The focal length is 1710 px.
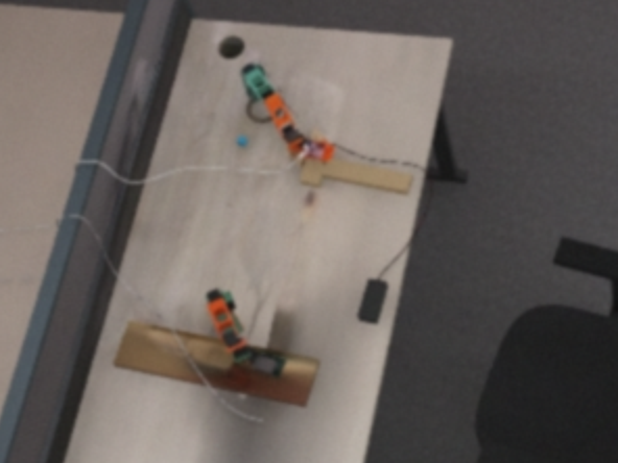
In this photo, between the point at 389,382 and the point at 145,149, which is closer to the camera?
the point at 145,149

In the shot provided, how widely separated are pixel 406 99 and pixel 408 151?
16.3 cm

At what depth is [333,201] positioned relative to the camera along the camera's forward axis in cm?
447.6

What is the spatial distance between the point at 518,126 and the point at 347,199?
41.28 inches

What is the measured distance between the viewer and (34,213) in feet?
15.195

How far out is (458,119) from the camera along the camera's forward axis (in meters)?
5.379

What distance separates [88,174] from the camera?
4245mm

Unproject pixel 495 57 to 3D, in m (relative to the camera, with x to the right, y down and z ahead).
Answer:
(0.597, -0.557, 5.462)

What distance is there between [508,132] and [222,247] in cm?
125.1

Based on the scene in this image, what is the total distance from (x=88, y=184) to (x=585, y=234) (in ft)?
5.361

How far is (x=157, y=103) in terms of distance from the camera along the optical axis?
15.251 feet

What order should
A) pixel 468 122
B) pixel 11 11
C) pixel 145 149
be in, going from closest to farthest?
pixel 145 149, pixel 11 11, pixel 468 122

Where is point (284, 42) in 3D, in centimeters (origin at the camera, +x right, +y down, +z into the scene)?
(-6.6, -52.3, 474.2)

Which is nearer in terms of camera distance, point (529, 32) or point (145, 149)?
point (145, 149)

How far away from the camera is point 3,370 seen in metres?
4.423

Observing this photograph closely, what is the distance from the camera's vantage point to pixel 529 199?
5.200 metres

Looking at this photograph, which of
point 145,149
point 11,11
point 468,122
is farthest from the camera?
point 468,122

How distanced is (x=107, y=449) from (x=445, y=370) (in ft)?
3.828

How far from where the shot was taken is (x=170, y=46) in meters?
4.697

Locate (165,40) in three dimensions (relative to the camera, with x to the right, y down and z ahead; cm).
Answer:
(-39.1, -52.2, 468.2)

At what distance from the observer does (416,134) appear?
4524mm

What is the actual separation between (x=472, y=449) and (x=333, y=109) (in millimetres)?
1062

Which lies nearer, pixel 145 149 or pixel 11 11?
pixel 145 149
